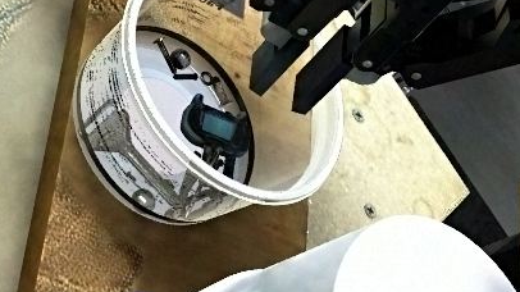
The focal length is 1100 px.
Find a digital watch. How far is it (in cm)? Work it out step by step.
Position in the image: (209, 122)
Endpoints: (181, 120), (248, 148)
Span in the image = √((248 − 181)² + (148 − 120)²) = 73 px
Real span ≈ 3.5 cm
Depth = focal length × real span ÷ span in the image = 1100 × 3.5 ÷ 73 = 52.7 cm
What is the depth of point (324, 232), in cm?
57.7
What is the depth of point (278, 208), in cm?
53.8
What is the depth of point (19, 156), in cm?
48.8
